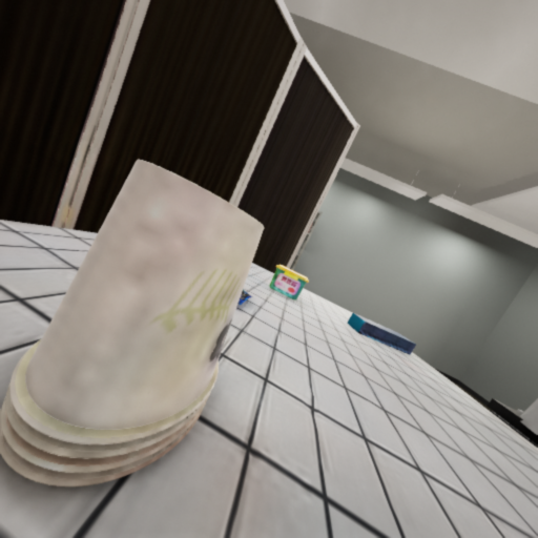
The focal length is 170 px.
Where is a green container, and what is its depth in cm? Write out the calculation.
Position in the image: (294, 290)
Endpoints: (273, 277), (301, 291)
Apparent size = sqrt((301 - 273)^2 + (291 - 277)^2) = 31 px
Actual size ≈ 7.7 cm
Depth = focal length * actual size / apparent size = 170 * 7.7 / 31 = 42.2 cm
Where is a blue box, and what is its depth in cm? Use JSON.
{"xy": [378, 337], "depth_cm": 41.0}
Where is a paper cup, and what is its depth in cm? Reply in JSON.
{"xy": [97, 478], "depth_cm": 5.3}
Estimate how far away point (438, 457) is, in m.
0.132
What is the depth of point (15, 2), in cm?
33.5
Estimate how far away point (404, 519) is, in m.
0.082
